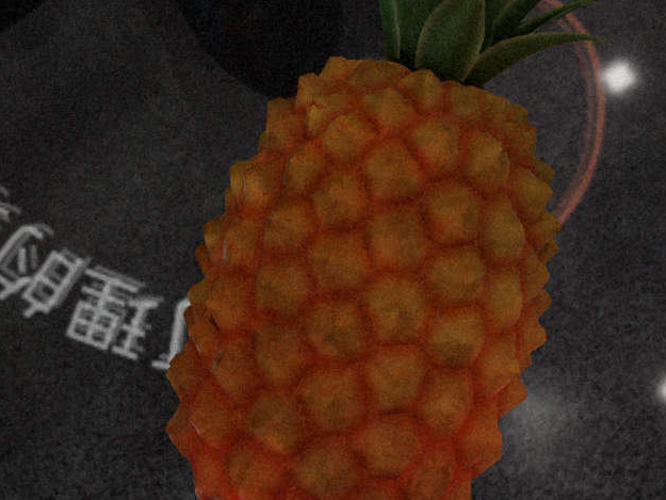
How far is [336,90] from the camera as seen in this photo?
0.23 m

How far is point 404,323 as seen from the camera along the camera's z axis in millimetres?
210

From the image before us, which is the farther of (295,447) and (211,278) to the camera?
(211,278)

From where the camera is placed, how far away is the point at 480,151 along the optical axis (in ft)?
0.71

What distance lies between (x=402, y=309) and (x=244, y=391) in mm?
46

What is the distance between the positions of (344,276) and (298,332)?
0.060 feet

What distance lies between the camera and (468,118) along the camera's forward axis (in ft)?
0.73

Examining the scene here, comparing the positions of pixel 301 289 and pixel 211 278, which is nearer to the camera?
pixel 301 289

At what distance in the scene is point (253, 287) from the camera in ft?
0.74

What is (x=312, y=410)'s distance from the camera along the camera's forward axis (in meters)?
0.22

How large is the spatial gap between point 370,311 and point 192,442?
0.215 ft

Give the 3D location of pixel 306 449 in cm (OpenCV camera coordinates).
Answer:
(-0.6, 4.8, 22.0)

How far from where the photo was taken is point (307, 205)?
22.0 centimetres

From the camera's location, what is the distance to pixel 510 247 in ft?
0.72

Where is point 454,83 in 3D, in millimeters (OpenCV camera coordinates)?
(31, -43, 232)

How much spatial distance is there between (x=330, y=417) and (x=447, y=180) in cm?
6.3
